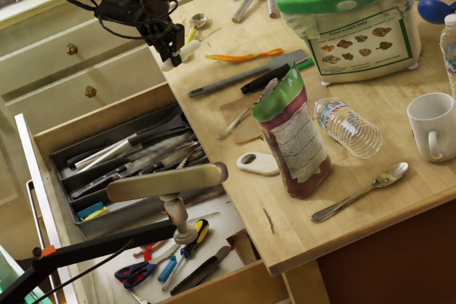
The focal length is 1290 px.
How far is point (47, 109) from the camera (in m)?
3.482
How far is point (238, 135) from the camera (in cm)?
250.2
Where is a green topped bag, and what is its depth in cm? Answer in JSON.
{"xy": [307, 162], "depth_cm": 224.7}
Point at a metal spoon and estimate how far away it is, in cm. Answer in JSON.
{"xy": [393, 171], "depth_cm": 224.2}
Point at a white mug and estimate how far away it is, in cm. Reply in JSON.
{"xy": [437, 125], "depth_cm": 218.0}
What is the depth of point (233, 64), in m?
2.746
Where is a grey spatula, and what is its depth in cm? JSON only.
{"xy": [291, 57], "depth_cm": 268.0}
